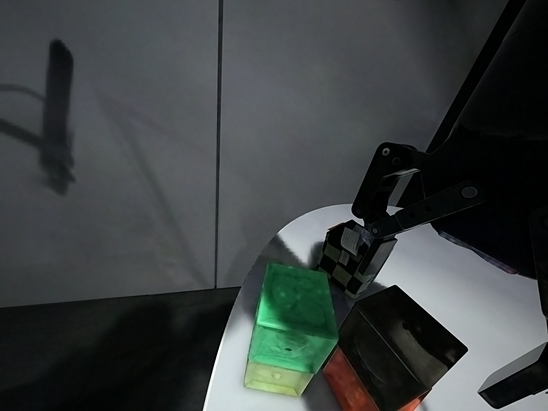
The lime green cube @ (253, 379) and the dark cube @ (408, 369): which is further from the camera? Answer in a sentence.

The lime green cube sits farther back.

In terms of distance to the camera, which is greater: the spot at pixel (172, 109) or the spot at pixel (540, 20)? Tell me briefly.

Farther: the spot at pixel (172, 109)

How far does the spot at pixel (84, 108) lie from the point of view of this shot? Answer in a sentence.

It's about 21 inches away.

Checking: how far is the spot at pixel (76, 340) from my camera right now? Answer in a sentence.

That's 29 inches.

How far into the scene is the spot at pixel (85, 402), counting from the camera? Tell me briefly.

Close to 24 inches.

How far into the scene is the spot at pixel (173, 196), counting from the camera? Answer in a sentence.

The spot at pixel (173, 196) sits about 28 inches away.

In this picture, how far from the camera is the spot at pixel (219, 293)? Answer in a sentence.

It's roughly 40 inches from the lens.

